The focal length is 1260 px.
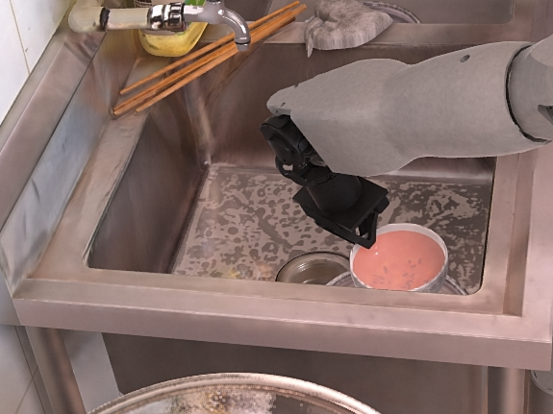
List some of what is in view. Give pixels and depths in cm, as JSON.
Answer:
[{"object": "grey cloth", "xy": [347, 29], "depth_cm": 167.5}, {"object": "silver tap", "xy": [217, 14], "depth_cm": 148.5}, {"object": "wooden chopstick", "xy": [226, 46], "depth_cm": 170.6}]

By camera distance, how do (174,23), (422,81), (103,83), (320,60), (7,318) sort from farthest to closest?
(320,60), (103,83), (174,23), (7,318), (422,81)

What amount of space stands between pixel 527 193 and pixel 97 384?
0.699 metres

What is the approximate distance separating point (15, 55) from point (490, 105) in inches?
23.15

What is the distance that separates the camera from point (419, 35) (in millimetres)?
1688

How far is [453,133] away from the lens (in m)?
1.179

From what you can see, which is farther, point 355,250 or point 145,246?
point 145,246

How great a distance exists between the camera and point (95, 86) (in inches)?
62.15

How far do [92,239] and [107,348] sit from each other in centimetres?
14.5

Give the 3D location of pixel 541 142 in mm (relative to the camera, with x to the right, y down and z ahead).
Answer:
(242, -59, 1163)

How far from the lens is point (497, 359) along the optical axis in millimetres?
1277

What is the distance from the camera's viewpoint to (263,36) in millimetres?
1711

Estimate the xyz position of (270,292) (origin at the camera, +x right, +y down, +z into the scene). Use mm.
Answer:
(-6, 93, 1362)

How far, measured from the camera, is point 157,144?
1.675 meters

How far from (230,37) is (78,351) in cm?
47.7

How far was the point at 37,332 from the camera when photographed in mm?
1438

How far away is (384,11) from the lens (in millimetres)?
2042

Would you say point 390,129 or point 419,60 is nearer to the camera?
point 390,129
